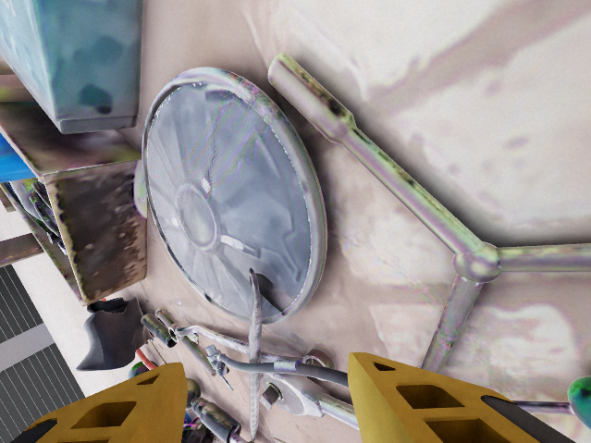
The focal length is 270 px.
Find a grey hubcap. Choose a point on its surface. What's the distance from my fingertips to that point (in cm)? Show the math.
Where the fingertips would meet: pixel (266, 366), depth ≈ 8.9 cm
Grey hubcap: pixel (237, 204), depth ≈ 18.0 cm
Ahead = object depth - fingertip depth = 18.0 - 8.9 = 9.1 cm
Right of the fingertips ≈ -1.6 cm
Down from the fingertips ≈ -6.5 cm
Total distance = √(ahead² + right² + down²) = √(9.1² + (-1.6)² + (-6.5)²) = 11.3 cm
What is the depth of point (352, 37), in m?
0.12
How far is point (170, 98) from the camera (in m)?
0.20
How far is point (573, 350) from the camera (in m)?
0.11
